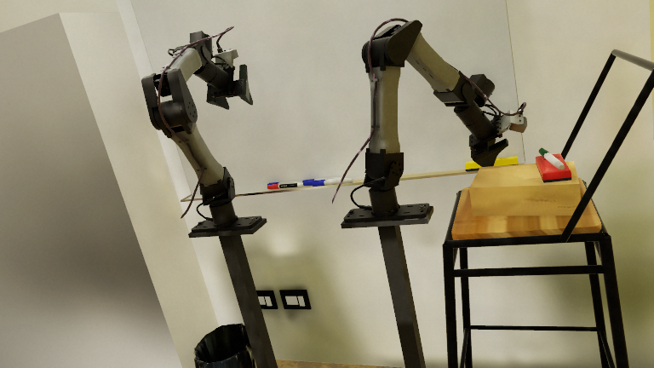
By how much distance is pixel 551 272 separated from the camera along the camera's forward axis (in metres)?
1.005

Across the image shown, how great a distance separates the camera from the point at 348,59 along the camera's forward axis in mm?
1460

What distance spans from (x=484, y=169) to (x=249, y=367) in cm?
116.0

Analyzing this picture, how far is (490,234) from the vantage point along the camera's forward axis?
3.421 ft

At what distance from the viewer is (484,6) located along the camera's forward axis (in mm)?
1282

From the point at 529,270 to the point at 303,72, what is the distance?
0.893 meters

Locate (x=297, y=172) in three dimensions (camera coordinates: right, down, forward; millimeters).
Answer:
(-101, -40, 1653)

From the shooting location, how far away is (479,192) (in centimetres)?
111.9

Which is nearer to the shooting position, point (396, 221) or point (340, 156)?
point (396, 221)

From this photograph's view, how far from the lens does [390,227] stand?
3.717 ft

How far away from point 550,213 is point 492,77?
456 millimetres

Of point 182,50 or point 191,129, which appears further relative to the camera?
point 182,50

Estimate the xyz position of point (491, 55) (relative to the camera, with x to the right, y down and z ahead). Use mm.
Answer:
(451, -351, 1315)

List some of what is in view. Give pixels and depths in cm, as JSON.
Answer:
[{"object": "brown cardboard box", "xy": [491, 183], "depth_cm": 112.4}, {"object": "chair", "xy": [506, 232], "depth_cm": 103.0}]

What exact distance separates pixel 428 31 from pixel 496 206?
0.550m

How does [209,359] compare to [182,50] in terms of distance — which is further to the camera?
[209,359]

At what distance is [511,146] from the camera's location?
1375mm

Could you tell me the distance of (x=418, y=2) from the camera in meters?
1.338
